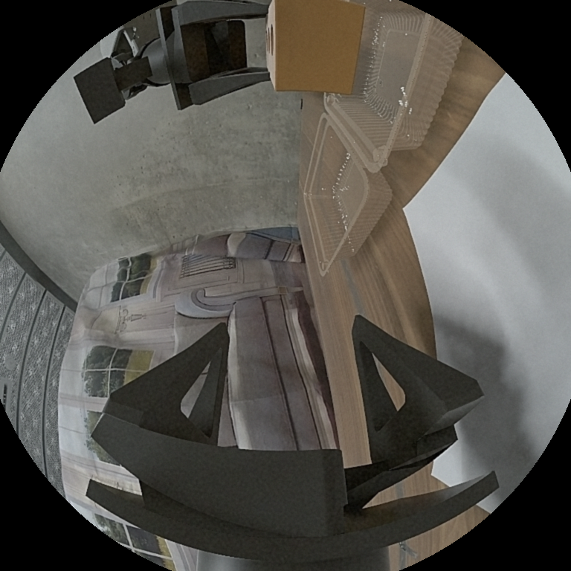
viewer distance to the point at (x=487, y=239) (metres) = 0.069
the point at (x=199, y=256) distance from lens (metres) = 0.648
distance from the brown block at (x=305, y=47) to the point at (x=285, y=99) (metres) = 0.511
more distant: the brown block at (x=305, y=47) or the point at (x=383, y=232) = point at (x=383, y=232)
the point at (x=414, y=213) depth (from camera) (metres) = 0.129
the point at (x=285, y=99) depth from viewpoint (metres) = 0.396
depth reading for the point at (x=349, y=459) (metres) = 0.289
